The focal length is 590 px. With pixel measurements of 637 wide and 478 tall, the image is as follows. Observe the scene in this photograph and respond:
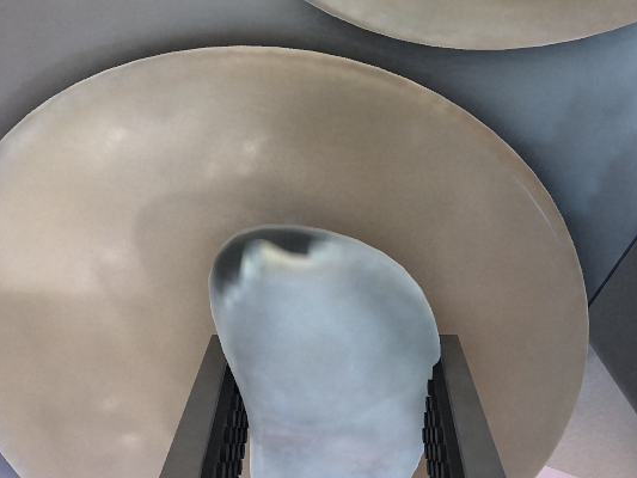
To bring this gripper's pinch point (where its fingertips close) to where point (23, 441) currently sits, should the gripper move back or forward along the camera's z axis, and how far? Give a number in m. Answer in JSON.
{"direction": "forward", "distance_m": 0.027}

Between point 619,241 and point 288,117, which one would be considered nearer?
point 288,117

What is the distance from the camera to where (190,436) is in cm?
10.4

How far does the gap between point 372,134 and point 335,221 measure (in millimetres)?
21

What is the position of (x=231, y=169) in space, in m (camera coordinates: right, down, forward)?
(-0.018, -0.014, 0.122)

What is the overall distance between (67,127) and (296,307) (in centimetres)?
5.8

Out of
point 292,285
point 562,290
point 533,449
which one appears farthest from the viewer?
point 533,449

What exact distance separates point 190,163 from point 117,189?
0.017m

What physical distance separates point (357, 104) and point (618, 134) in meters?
0.060

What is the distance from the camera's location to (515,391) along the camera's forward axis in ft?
0.471

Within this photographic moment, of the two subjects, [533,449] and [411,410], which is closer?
[411,410]

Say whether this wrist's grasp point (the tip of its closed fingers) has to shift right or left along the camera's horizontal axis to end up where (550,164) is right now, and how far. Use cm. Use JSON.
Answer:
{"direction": "right", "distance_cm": 4.9}

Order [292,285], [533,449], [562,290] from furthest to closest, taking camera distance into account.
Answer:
[533,449] > [562,290] > [292,285]

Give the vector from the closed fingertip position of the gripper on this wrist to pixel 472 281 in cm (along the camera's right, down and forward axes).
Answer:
(3.1, -2.1, 0.0)

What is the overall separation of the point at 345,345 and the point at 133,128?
5.9 centimetres

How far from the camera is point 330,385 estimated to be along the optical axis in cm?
11.4

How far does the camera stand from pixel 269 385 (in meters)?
0.112

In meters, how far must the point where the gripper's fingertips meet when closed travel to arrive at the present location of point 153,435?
0.055

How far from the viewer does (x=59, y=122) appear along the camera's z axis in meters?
0.118

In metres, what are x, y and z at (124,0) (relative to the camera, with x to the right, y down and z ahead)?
(-0.039, -0.048, 0.121)

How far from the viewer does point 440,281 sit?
0.132 metres

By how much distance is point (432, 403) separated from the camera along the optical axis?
0.370ft

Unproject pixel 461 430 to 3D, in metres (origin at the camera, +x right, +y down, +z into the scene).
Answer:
(0.025, 0.034, 0.104)

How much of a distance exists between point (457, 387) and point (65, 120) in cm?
9.2

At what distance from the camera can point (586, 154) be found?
0.131 metres

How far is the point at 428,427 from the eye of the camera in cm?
12.1

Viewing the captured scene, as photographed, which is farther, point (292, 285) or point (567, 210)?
point (567, 210)
